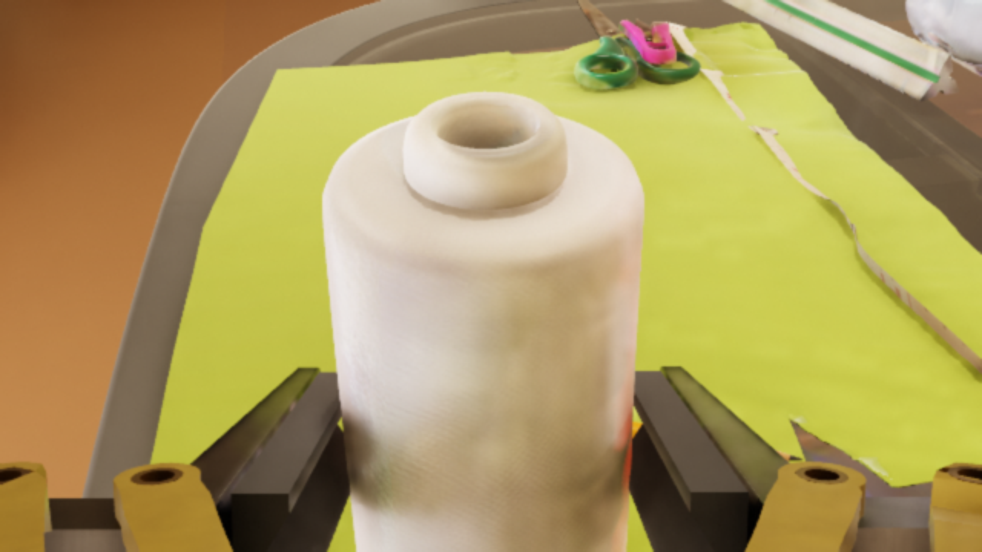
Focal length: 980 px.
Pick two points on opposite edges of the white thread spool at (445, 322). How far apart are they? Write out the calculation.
Real span ≈ 4.8 cm
Endpoints: (333, 322), (637, 322)
Span in pixels = 637 - 333 = 304 px
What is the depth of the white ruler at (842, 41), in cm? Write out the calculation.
Real span ≈ 2.6 cm
Endpoints: (835, 58), (857, 13)
Span in pixels = √((857 - 835)² + (58 - 13)²) = 50 px
Distance from the camera = focal length · real span / span in pixels = 980 · 2.6 / 50 = 51.0 cm
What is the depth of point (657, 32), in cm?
55.3
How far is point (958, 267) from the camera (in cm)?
37.2
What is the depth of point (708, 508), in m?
0.128
